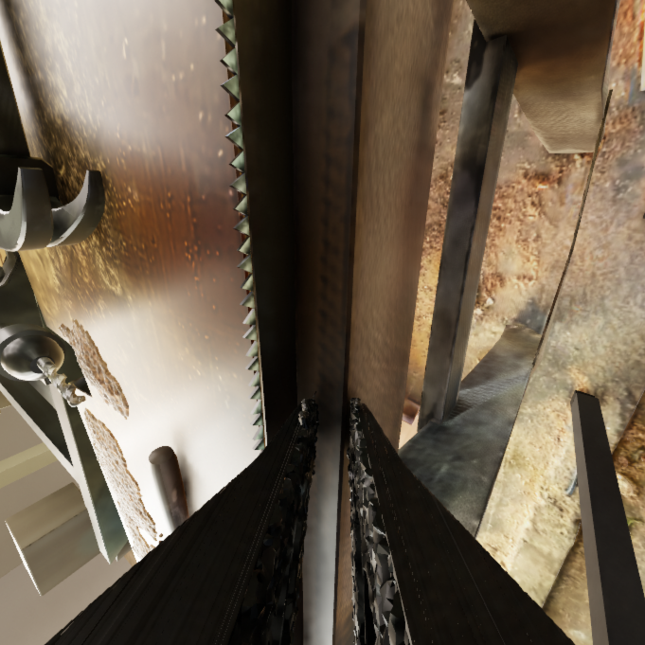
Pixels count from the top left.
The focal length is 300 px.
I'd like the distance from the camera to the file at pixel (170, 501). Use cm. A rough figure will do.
22 centimetres
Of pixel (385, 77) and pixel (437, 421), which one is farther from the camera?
pixel (437, 421)
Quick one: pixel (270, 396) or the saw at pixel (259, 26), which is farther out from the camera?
pixel (270, 396)
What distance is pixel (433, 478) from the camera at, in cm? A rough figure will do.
30 centimetres
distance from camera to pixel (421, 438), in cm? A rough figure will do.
36 centimetres
